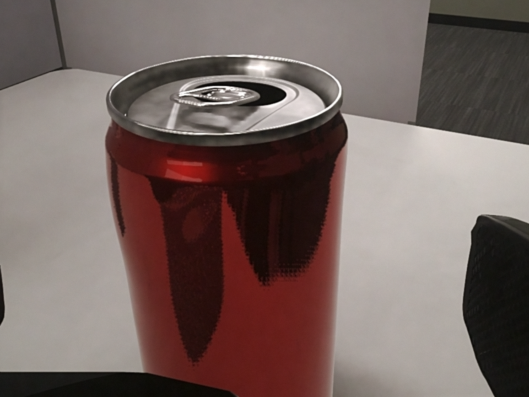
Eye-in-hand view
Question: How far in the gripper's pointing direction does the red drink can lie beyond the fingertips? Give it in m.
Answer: around 0.007m

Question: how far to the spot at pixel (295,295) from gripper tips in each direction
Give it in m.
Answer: right by 0.013m, then down by 0.017m, then forward by 0.016m

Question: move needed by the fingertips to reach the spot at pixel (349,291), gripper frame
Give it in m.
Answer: right by 0.044m, then down by 0.098m, then forward by 0.161m

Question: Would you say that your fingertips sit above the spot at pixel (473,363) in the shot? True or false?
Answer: true

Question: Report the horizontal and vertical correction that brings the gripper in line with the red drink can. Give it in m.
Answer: right by 0.003m, then up by 0.018m

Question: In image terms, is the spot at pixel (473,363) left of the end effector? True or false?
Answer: false

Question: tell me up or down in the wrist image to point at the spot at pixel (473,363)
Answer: down

